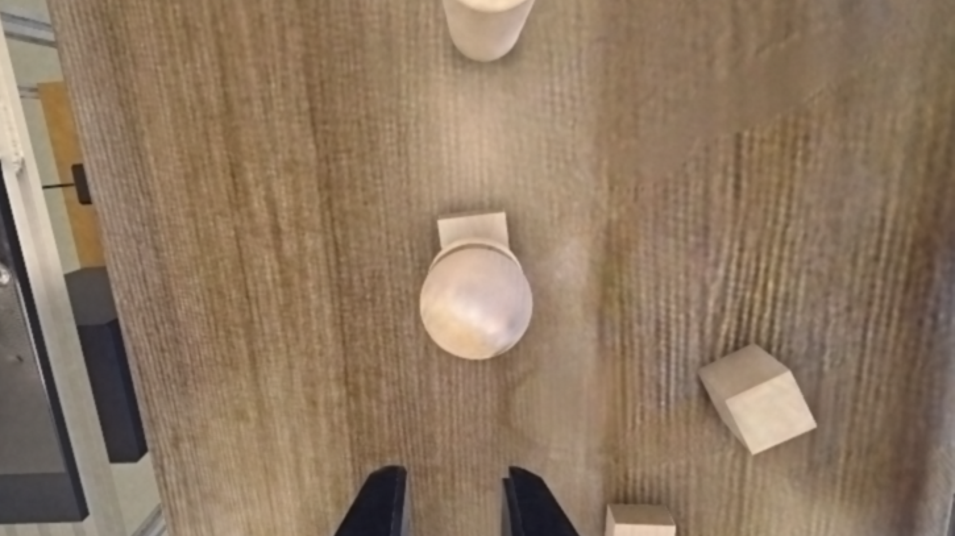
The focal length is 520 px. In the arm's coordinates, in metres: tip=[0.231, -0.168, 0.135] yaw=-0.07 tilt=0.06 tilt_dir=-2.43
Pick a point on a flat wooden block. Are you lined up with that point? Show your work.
Flat wooden block: at (448, 235)
Going straight down, the gripper lands at: (461, 373)
Offset right in the picture ≈ -0.006 m
Offset up in the picture ≈ 0.072 m
Picture right, in the arm's axes = (cos(yaw), sin(yaw)) = (cos(-0.07), sin(-0.07)) = (0.998, -0.070)
Picture up, in the arm's axes = (-sin(yaw), cos(yaw)) = (0.070, 0.998)
Move = offset right × picture right + offset up × picture up = -0.006 × (0.998, -0.070) + 0.072 × (0.070, 0.998) = (-0.001, 0.072) m
Target = tip + move = (0.231, -0.168) + (-0.001, 0.072) = (0.230, -0.096) m
Distance to move = √((-0.001)² + 0.072²) = 0.072 m
Lined up (within 0.02 m)? 0.072 ≥ 0.02, so no
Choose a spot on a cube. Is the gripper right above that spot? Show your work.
Cube: at (768, 393)
Going straight down, the gripper lands at: (461, 373)
Offset right in the picture ≈ 0.129 m
Offset up in the picture ≈ 0.008 m, after correcting for the viewing angle (in raw pixels, the point is below the landing spot)
Picture right, in the arm's axes = (cos(yaw), sin(yaw)) = (cos(-0.07), sin(-0.07)) = (0.998, -0.070)
Picture up, in the arm's axes = (-sin(yaw), cos(yaw)) = (0.070, 0.998)
Move = offset right × picture right + offset up × picture up = 0.129 × (0.998, -0.070) + 0.008 × (0.070, 0.998) = (0.129, -0.001) m
Target = tip + move = (0.231, -0.168) + (0.129, -0.001) = (0.360, -0.169) m
Distance to move = √(0.129² + (-0.001)²) = 0.129 m
Lined up (within 0.02 m)? 0.129 ≥ 0.02, so no
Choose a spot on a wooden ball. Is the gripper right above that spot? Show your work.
Wooden ball: at (477, 296)
Going straight down, the gripper lands at: (461, 373)
Offset right in the picture ≈ 0.007 m
Offset up in the picture ≈ 0.060 m
Picture right, in the arm's axes = (cos(yaw), sin(yaw)) = (cos(-0.07), sin(-0.07)) = (0.998, -0.070)
Picture up, in the arm's axes = (-sin(yaw), cos(yaw)) = (0.070, 0.998)
Move = offset right × picture right + offset up × picture up = 0.007 × (0.998, -0.070) + 0.060 × (0.070, 0.998) = (0.011, 0.059) m
Target = tip + move = (0.231, -0.168) + (0.011, 0.059) = (0.242, -0.109) m
Distance to move = √(0.011² + 0.059²) = 0.060 m
Lined up (within 0.02 m)? 0.060 ≥ 0.02, so no
